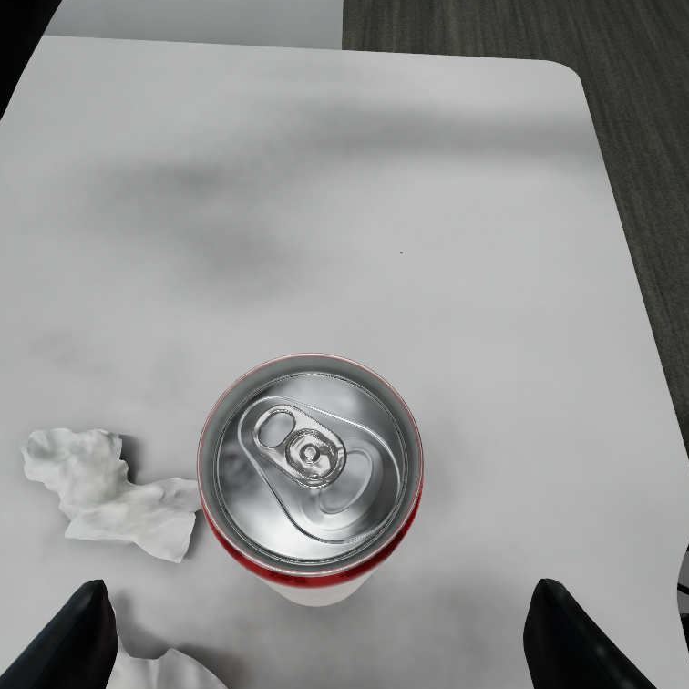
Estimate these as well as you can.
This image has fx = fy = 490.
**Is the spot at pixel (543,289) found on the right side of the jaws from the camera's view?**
Yes

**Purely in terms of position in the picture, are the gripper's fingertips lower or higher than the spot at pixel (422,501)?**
Lower

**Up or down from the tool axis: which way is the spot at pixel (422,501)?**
Down

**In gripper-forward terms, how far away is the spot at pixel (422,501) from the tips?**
11.5 cm

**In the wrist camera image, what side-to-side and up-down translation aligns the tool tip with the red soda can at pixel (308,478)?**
Left by 0.3 cm, then up by 3.3 cm

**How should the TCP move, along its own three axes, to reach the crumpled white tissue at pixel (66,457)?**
Left by 11.9 cm, then down by 3.3 cm, then forward by 10.5 cm

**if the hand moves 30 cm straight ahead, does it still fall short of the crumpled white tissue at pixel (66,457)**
No

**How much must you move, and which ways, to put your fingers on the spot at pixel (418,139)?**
Right by 8.0 cm, then up by 10.2 cm, then forward by 34.2 cm

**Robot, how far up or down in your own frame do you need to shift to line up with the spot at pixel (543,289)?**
Up by 1.3 cm

